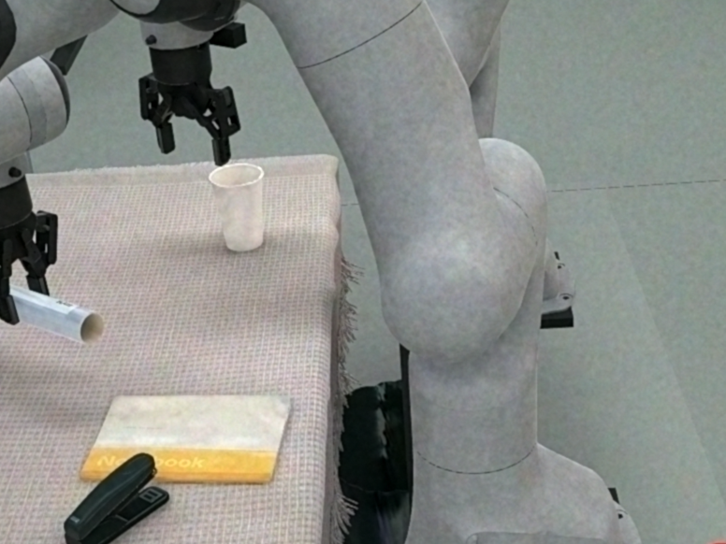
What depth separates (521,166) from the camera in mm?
1091

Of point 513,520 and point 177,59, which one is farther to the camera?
point 177,59

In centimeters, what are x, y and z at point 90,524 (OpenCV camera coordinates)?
(-26.4, 24.5, 126.3)

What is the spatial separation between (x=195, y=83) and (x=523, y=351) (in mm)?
715

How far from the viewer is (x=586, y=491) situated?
3.864 ft

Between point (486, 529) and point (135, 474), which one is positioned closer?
point (486, 529)

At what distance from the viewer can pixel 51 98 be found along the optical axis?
4.265 ft

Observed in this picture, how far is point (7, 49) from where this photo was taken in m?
1.129

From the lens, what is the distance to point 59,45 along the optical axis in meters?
1.155

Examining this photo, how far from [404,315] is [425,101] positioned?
0.159m

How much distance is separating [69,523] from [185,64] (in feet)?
2.039

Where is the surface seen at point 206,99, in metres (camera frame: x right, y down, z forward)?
(-0.196, -0.216, 1.656)

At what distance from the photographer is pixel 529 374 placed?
3.607 feet

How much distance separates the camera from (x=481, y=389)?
1.083m

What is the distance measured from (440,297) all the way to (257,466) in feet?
1.607

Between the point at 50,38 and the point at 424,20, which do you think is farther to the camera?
the point at 50,38

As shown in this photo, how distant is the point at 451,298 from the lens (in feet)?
3.131
